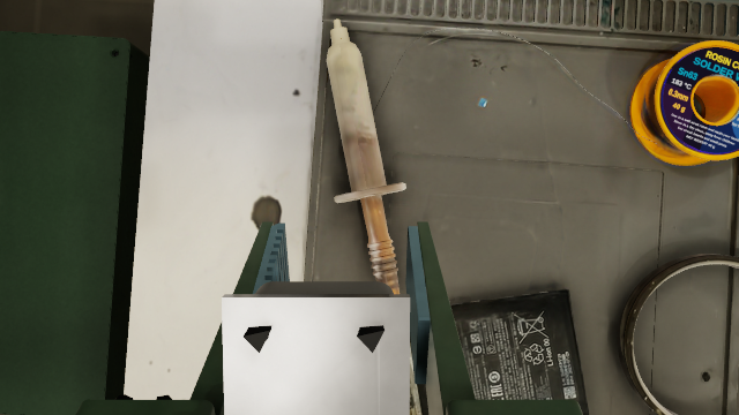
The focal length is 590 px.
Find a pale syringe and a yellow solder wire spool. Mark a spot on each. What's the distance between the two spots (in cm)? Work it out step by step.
Pale syringe: at (344, 96), depth ~ 28.3 cm
Yellow solder wire spool: at (676, 115), depth ~ 27.0 cm
Gap in the image plane ~ 15.3 cm
Depth gap = 28.3 - 27.0 = 1.3 cm
Distance = sqrt(gap in the image plane**2 + depth gap**2) = sqrt(15.3**2 + 1.3**2) = 15.4 cm
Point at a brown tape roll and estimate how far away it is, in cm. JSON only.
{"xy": [635, 384], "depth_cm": 28.4}
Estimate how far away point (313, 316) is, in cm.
8.5
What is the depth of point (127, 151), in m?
0.801
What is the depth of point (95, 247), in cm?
78.3
